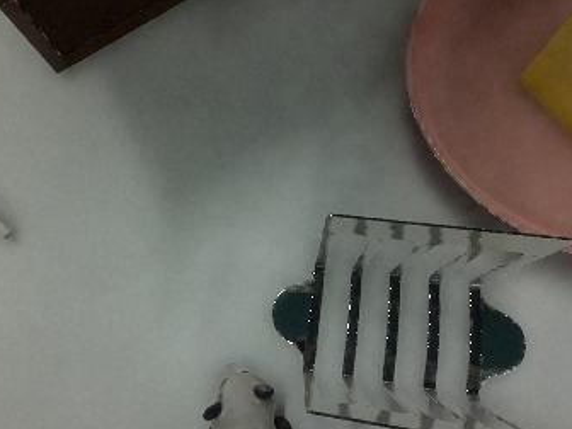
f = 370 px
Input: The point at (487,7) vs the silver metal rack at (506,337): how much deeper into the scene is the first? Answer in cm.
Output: 6.1cm
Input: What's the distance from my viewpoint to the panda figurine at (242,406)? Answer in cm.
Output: 13.9cm
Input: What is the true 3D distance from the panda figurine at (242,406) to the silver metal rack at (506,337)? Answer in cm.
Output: 12.6cm
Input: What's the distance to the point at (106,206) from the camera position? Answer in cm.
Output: 20.6cm
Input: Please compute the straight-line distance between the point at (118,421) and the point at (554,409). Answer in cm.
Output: 20.5cm
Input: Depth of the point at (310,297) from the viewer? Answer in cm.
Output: 18.4cm
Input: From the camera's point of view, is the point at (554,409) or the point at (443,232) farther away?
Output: The point at (554,409)
